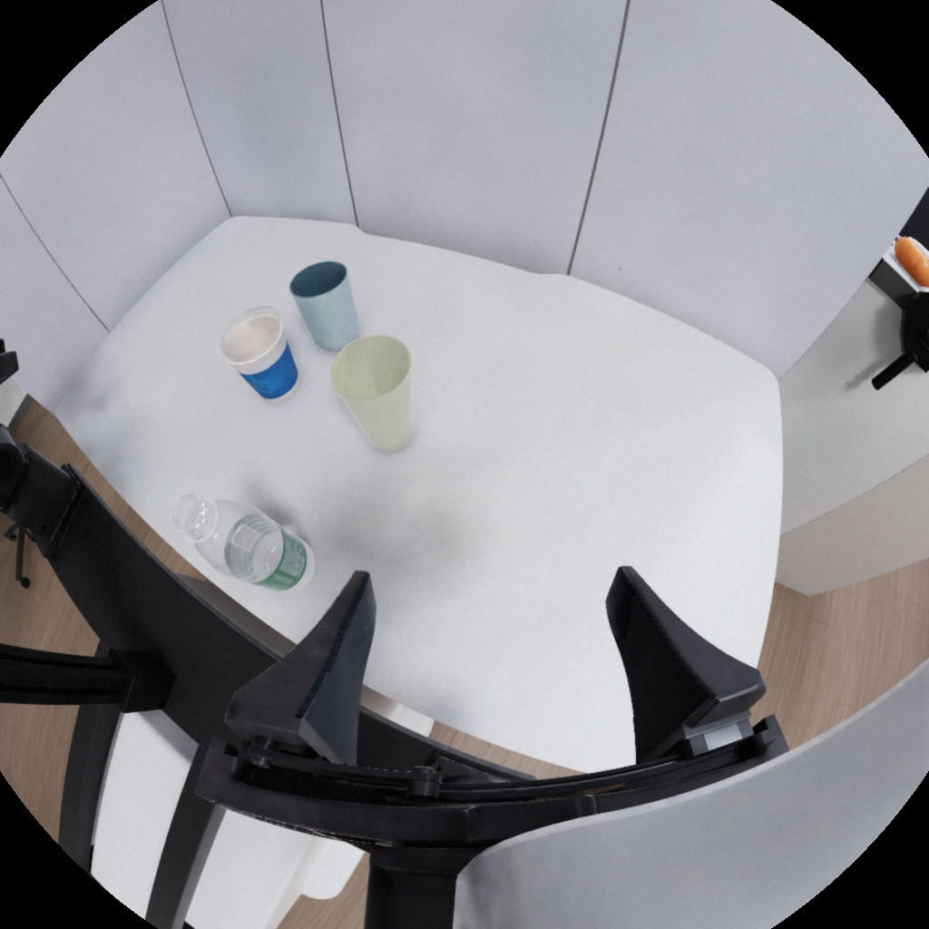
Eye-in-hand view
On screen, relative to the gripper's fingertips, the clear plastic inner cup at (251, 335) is higher.
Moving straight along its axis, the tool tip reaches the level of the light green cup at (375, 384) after 10.9 inches.
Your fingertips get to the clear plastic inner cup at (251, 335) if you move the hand 10.5 inches to the left, 1.9 inches up and 12.7 inches forward.
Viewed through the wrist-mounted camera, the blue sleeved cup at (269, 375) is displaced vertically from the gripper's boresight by 0.2 inches up.
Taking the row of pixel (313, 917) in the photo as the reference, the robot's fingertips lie above it.
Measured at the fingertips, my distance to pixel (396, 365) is 10.8 inches.
